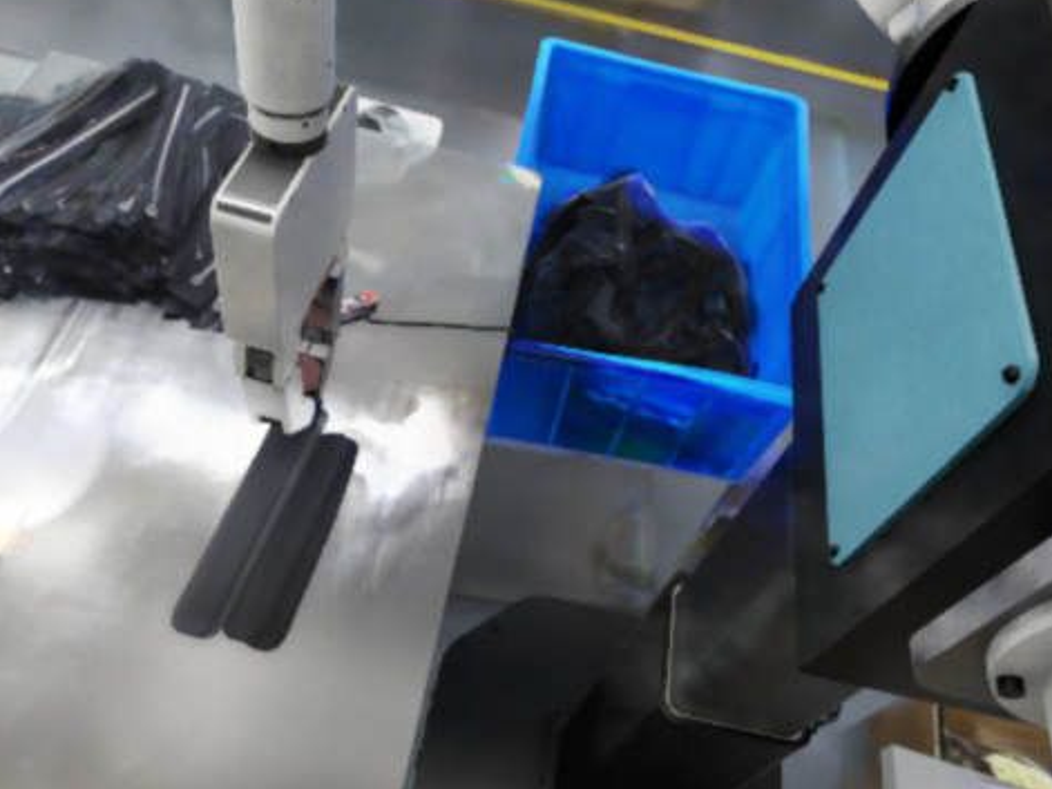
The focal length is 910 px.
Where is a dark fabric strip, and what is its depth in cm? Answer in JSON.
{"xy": [266, 580], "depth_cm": 69.3}
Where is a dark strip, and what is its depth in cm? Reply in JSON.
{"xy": [173, 130], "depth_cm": 88.4}
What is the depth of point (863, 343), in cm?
50.7
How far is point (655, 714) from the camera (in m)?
0.818
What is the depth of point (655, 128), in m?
1.371
